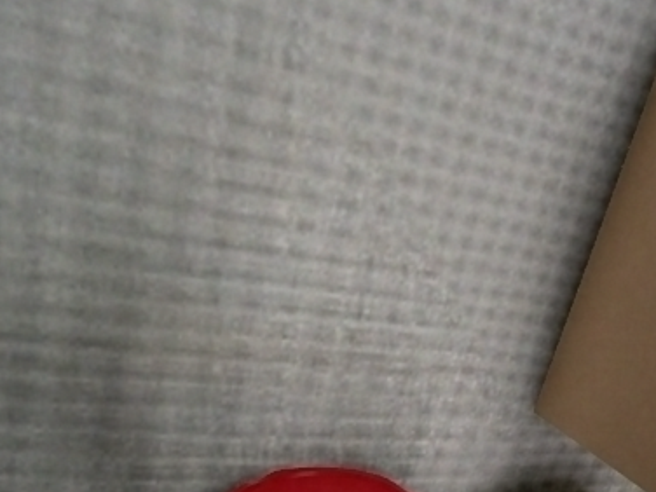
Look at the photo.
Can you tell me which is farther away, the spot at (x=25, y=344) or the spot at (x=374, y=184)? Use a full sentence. Of the spot at (x=25, y=344) and the spot at (x=374, y=184), the one farther from the camera is the spot at (x=374, y=184).
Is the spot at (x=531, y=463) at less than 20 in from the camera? yes
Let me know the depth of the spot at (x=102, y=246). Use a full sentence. From the lens, the spot at (x=102, y=246) is about 5.6 in away.
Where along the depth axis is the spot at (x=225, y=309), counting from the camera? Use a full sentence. The spot at (x=225, y=309) is at a depth of 6.2 in.
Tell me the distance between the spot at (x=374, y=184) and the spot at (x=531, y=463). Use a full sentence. As the crow flies, the spot at (x=374, y=184) to the spot at (x=531, y=463) is 5.1 in.
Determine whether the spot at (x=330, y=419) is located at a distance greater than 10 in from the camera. no
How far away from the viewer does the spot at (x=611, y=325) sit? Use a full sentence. The distance from the camera to the spot at (x=611, y=325) comes out to 7.2 in.
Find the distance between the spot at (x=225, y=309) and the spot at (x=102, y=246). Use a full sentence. The spot at (x=225, y=309) and the spot at (x=102, y=246) sit about 1.5 in from each other.
